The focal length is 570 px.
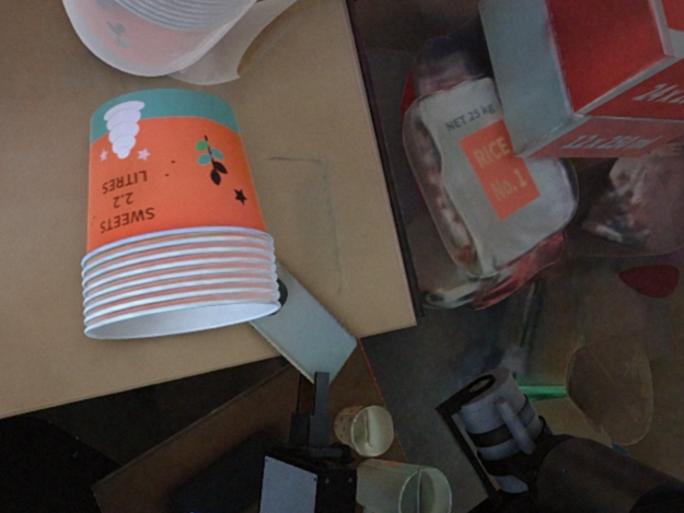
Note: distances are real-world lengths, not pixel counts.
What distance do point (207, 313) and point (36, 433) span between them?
40.3 cm

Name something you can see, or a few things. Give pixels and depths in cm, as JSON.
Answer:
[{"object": "black power bank", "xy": [219, 476], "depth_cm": 76.3}]

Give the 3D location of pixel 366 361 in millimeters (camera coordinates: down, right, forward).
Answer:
(170, 39, 932)

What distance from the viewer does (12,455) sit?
794 mm

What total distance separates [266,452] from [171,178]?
370 mm

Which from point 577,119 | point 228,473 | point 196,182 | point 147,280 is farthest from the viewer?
point 577,119

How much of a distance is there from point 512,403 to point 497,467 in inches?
2.91

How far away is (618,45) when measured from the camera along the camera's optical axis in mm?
826

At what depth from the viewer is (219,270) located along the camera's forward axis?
45.5cm

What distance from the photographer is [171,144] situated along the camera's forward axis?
475mm

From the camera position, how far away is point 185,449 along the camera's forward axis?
77.2 cm

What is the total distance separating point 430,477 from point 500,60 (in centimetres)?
73.4

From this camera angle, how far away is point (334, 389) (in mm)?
896

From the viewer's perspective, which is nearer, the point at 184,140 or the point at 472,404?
the point at 184,140

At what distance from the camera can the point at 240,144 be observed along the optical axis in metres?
0.532

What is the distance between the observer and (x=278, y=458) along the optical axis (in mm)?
655

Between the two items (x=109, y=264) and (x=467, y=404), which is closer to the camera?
(x=109, y=264)

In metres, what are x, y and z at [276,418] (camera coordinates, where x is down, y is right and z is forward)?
(0.235, -0.095, 0.842)
